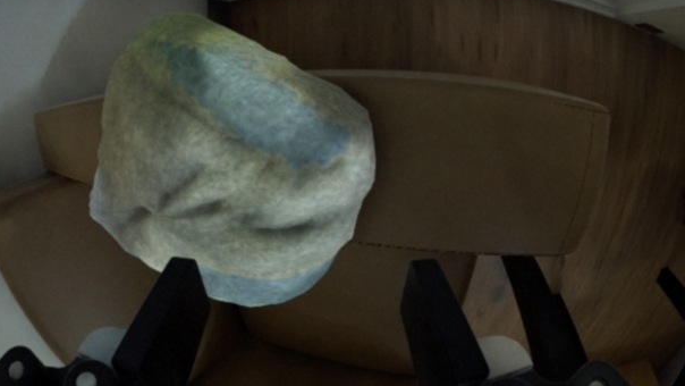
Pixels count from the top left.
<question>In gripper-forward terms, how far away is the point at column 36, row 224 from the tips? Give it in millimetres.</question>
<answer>143 mm</answer>
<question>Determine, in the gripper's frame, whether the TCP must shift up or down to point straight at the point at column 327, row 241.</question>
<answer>down</answer>
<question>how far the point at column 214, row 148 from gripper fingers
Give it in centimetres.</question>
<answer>6.2 cm</answer>
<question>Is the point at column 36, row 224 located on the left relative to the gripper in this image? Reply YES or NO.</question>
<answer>YES</answer>
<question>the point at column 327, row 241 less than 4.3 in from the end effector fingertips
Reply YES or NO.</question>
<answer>YES</answer>
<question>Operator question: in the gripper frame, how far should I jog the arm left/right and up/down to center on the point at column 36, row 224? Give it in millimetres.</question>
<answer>left by 393 mm, down by 102 mm</answer>
